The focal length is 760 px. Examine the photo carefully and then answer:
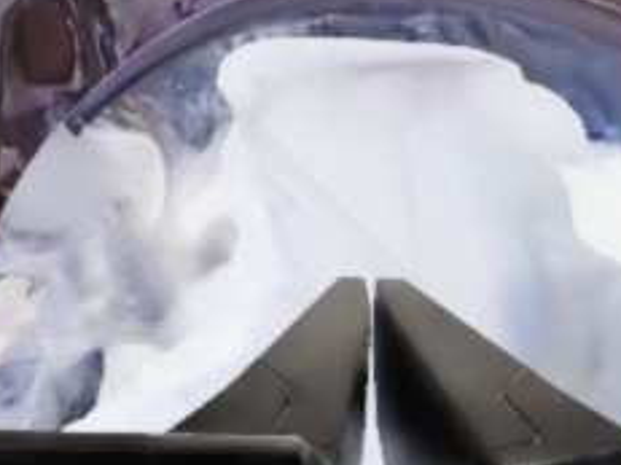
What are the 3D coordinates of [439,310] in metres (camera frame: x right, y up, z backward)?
(0.016, -0.010, -0.092)

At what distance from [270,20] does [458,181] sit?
151mm

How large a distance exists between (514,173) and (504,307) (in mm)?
51

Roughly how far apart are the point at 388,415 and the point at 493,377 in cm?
2.3

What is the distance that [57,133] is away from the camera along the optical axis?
16.55 inches

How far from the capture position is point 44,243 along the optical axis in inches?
17.45

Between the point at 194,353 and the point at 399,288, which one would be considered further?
the point at 194,353

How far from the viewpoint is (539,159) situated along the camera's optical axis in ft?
0.93

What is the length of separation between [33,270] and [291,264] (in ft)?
0.61

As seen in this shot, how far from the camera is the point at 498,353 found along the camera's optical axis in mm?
79

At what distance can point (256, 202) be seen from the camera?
32.6cm

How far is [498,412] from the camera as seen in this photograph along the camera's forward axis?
0.07 metres

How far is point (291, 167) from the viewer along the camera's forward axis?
0.29 m

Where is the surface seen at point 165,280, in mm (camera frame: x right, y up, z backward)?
(-80, -27, -416)

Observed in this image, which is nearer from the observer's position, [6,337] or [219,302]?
[6,337]

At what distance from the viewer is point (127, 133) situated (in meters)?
0.42

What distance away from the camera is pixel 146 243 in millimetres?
421

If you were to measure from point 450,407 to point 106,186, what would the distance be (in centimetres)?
39.4

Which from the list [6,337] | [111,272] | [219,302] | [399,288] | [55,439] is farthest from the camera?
[111,272]

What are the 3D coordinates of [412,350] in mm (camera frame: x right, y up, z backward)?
(11, -13, -80)

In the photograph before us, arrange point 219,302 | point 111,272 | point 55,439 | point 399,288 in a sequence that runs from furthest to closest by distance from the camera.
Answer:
point 111,272 > point 219,302 > point 399,288 > point 55,439
